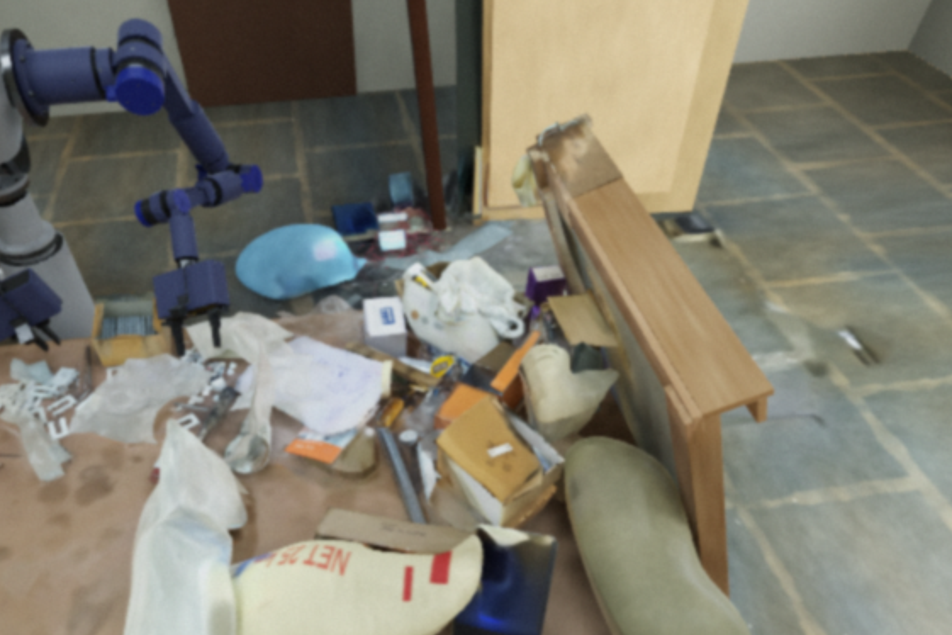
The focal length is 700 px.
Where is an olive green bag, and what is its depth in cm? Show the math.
Pixel: (628, 511)
Opposite edges: (602, 613), (700, 563)
Size in pixels = √((700 - 602)² + (613 - 563)²) = 110 px
Actual size ≈ 16.2 cm
Depth = focal length · actual size / size in pixels = 700 · 16.2 / 110 = 103.1 cm
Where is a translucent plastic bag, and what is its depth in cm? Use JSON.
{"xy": [134, 396], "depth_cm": 141.3}
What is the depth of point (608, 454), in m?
1.099
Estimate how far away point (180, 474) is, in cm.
109.5
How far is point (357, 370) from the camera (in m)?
1.432
